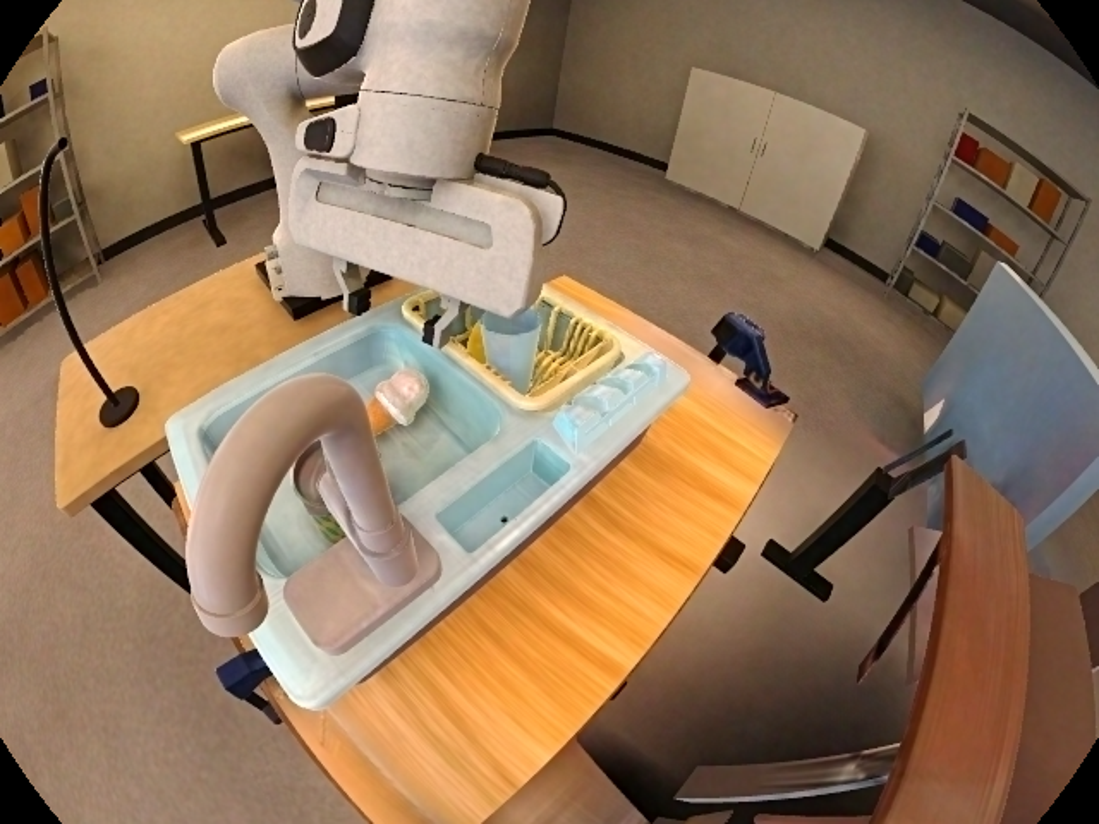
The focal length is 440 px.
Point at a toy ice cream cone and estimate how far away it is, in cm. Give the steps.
Pixel: (414, 388)
Edges: (391, 379), (406, 425)
Size in pixels = sqrt((406 - 391)^2 + (425 - 379)^2) = 48 px
Real size ≈ 4.1 cm
Distance from the camera = focal length * real size / size in pixels = 440 * 4.1 / 48 = 37.6 cm
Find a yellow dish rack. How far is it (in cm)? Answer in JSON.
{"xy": [589, 361], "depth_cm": 41.7}
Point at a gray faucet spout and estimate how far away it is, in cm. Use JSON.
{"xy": [253, 483], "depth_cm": 8.3}
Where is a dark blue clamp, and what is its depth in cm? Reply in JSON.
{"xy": [742, 332], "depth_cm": 48.2}
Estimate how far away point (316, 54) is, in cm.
18.3
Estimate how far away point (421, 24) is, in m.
0.156
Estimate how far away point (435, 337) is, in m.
0.296
